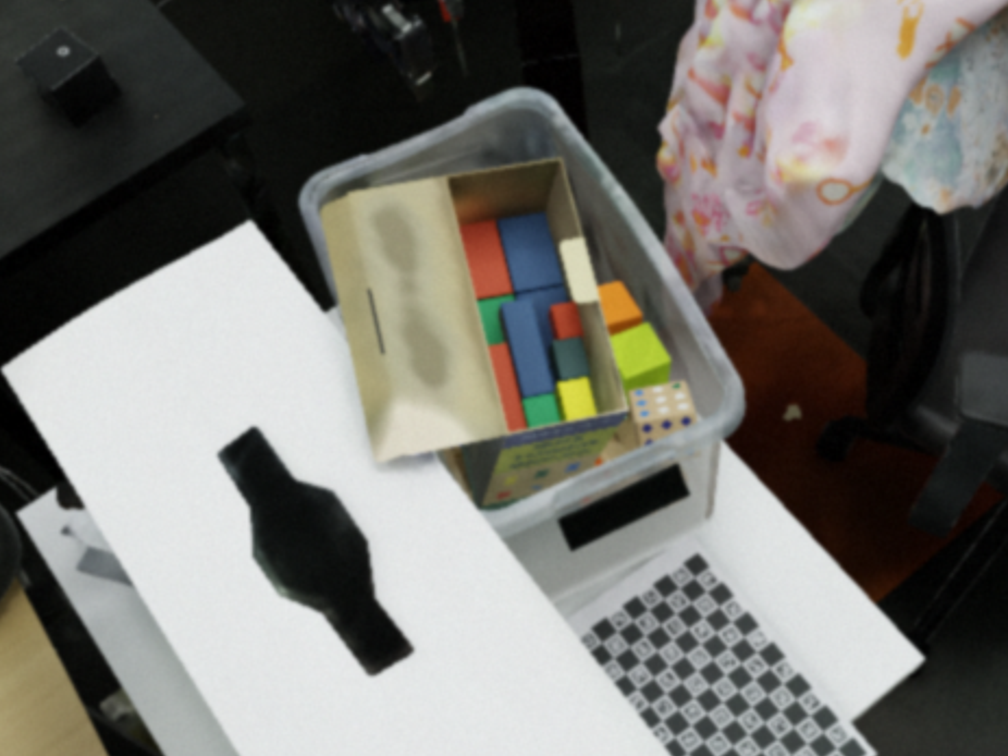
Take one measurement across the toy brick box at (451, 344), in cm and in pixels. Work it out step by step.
True size ≈ 20.2 cm
Endpoints: (352, 366), (602, 312)
Size in the image = √((602 - 352)² + (366 - 312)²) = 256 px
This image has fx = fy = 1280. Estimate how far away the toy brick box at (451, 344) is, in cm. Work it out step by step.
Depth = focal length · true size / size in the image = 1280 · 20.2 / 256 = 101.0 cm
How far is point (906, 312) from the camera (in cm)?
150.7
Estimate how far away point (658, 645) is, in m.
1.30
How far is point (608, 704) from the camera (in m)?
0.89
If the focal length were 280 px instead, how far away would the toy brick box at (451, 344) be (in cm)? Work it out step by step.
Depth = focal length · true size / size in the image = 280 · 20.2 / 256 = 22.1 cm
